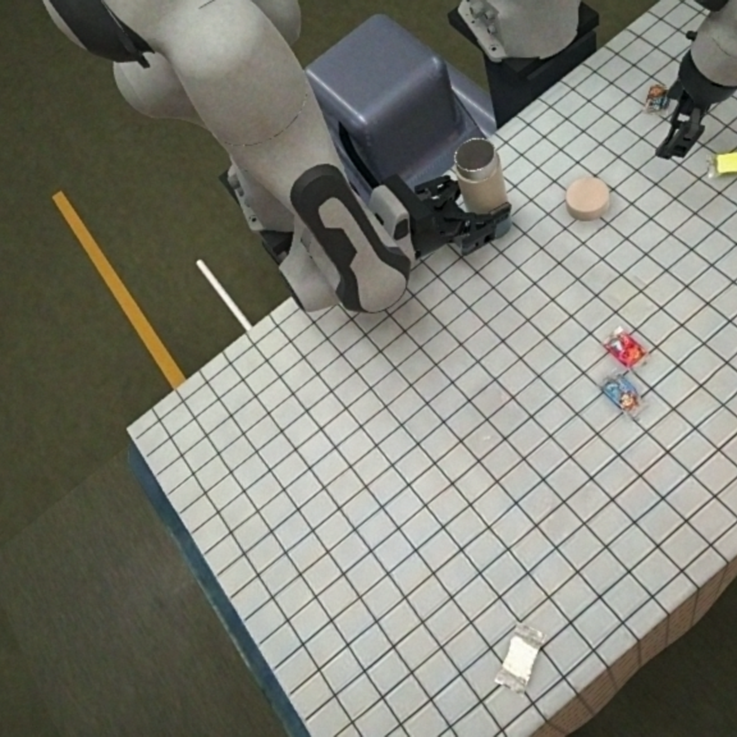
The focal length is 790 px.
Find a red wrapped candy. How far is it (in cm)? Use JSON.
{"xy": [625, 346], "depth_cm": 106.7}
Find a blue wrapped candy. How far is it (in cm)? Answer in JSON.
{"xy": [627, 398], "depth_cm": 103.7}
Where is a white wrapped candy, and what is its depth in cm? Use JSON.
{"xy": [521, 662], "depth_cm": 93.8}
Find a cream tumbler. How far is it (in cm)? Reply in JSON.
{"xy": [476, 186], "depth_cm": 108.1}
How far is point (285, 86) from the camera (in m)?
0.730
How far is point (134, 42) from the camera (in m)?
0.691
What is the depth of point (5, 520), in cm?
208.1
